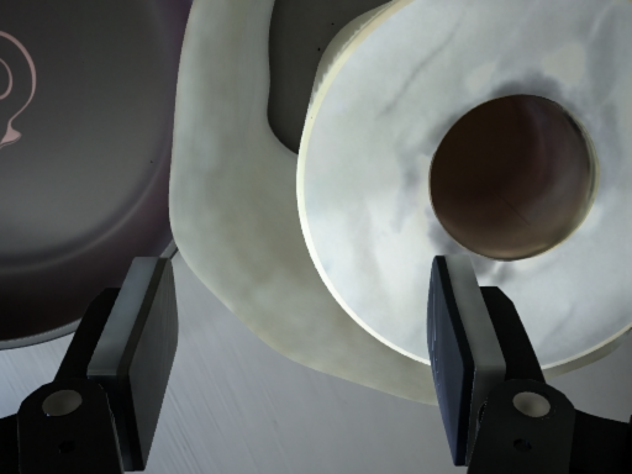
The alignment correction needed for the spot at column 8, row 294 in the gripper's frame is 8 inches left and 7 inches down.
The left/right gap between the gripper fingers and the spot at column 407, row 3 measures 1 inch right.
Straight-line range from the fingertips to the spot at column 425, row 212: 2 inches.
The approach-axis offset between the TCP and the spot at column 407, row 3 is 2 inches.
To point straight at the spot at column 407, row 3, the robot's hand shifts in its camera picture up.
